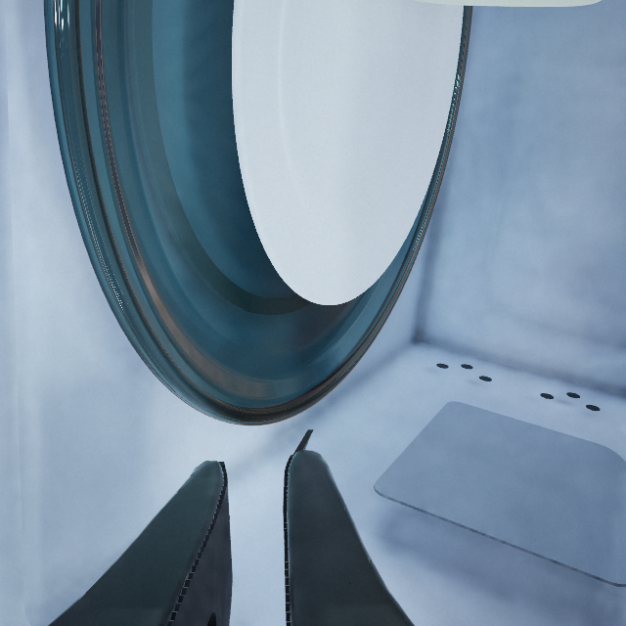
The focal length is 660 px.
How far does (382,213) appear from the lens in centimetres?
24.1

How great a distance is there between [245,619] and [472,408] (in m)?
0.16

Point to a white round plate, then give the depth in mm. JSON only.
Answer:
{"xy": [326, 205], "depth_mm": 209}

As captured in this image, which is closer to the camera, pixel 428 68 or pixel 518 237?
pixel 428 68

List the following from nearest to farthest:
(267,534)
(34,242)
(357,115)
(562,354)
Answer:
(34,242) → (267,534) → (357,115) → (562,354)

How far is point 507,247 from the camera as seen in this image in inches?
13.57

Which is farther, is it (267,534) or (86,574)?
(267,534)

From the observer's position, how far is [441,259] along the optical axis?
14.00 inches

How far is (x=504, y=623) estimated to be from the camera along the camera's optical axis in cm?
17.0

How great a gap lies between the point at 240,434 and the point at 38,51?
0.14m

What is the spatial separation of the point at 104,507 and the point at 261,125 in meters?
0.10

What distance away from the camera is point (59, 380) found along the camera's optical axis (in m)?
0.14

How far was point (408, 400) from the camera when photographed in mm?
295

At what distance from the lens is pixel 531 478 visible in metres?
0.24

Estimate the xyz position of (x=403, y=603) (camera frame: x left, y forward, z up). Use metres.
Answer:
(-0.024, 0.173, -0.076)

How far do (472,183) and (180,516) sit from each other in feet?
0.98

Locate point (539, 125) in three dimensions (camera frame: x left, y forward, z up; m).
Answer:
(-0.112, 0.324, 0.092)

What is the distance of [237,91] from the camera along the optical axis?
141mm
